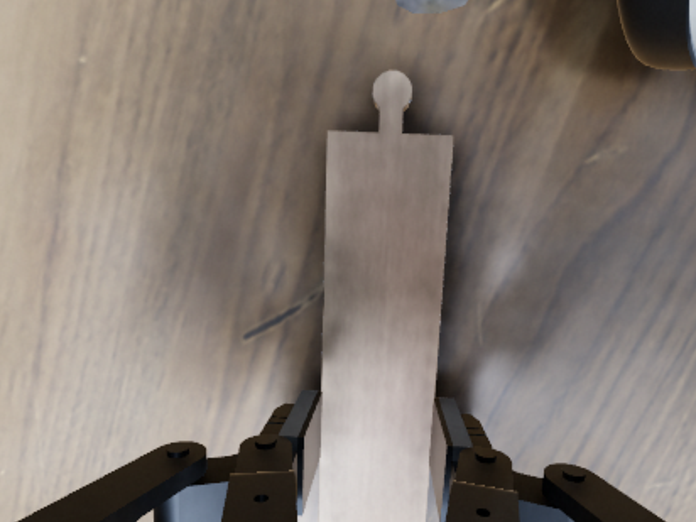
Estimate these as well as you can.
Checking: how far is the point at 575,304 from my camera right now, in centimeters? 14.9 centimetres
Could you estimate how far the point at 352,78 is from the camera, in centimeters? 15.0 centimetres
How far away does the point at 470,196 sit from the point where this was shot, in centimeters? 14.9 centimetres
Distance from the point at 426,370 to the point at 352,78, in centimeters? 9.0 centimetres
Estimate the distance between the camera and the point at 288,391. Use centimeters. 15.9 centimetres
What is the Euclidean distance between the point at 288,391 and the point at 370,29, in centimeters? 11.4 centimetres
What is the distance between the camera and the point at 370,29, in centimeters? 14.9 centimetres
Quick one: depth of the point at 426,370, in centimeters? 14.5 centimetres
